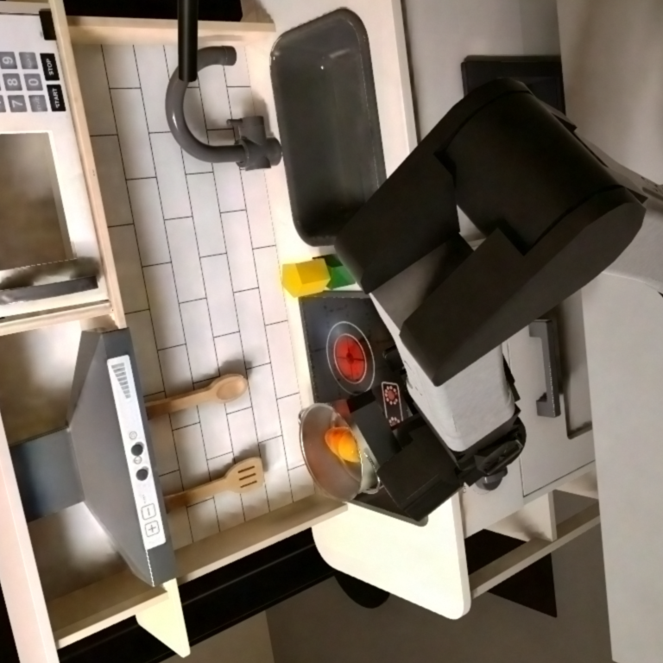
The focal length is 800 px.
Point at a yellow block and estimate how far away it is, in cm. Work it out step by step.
Location: (297, 280)
Edge pixels: (282, 282), (328, 272)
Apparent size = sqrt((328 - 282)^2 + (282 - 272)^2) = 47 px
True size ≈ 5.3 cm
Depth = focal length * true size / apparent size = 800 * 5.3 / 47 = 90.2 cm
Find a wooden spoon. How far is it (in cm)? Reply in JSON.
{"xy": [225, 388], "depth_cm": 97.9}
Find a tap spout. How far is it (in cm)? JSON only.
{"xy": [180, 125], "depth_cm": 88.5}
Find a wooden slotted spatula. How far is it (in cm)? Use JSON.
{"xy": [231, 476], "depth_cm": 99.1}
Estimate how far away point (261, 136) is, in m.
0.958
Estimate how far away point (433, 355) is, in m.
0.372
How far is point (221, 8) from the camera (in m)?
1.772
